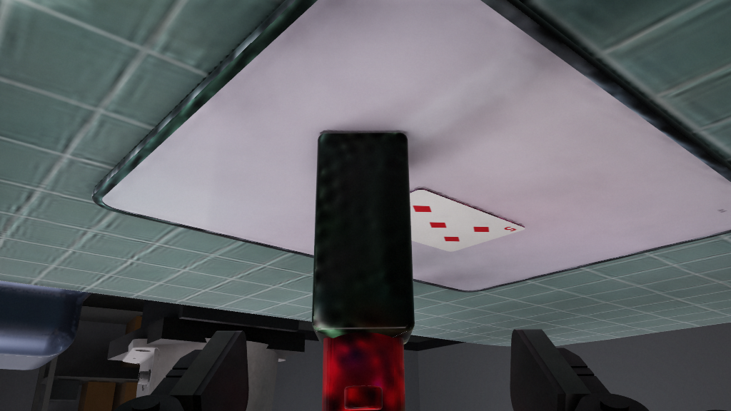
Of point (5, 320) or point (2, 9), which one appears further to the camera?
point (5, 320)

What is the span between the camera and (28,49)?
0.181m

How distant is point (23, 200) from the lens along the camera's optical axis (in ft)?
0.967

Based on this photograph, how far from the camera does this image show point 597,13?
0.547 ft

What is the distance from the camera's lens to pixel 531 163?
0.813 feet

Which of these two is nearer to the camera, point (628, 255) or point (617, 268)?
point (628, 255)

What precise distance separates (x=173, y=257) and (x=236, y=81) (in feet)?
0.759

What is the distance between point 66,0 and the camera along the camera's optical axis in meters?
0.161

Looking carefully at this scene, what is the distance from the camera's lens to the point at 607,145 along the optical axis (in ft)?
0.762

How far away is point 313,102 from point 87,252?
25.0 centimetres

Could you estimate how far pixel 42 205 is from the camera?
0.300 metres

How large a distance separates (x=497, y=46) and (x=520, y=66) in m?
0.014

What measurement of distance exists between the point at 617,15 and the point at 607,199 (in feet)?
0.452

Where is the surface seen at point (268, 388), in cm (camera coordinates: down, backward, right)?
(21.3, -65.9, -11.3)

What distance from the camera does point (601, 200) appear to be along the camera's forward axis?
287 mm

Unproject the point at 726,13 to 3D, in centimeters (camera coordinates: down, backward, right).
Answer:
(-5.7, -16.7, 10.6)

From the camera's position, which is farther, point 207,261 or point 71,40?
point 207,261
